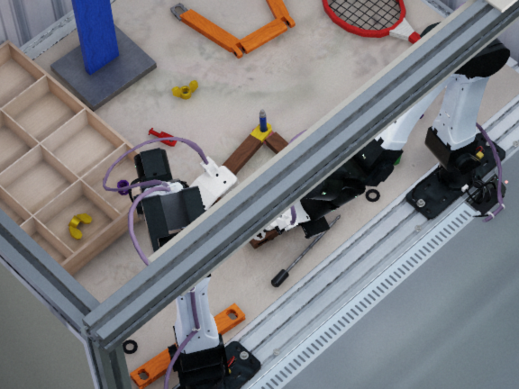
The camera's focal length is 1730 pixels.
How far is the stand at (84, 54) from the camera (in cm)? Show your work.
Actual size ~ 15.2 cm
Endpoints: (57, 75), (119, 29)
Size in the image = sqrt((119 - 57)**2 + (75 - 29)**2) = 77 px
Depth = focal length * actual size / size in the image = 1730 * 15.2 / 77 = 341.5 cm
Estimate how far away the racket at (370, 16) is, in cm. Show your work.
Actual size ~ 16.0 cm
Endpoints: (324, 10), (407, 21)
Size in the image = sqrt((407 - 324)**2 + (21 - 10)**2) = 84 px
Depth = focal length * actual size / size in the image = 1730 * 16.0 / 84 = 329.5 cm
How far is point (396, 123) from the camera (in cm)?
280.0
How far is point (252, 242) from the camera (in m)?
3.01
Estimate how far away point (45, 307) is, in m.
1.89
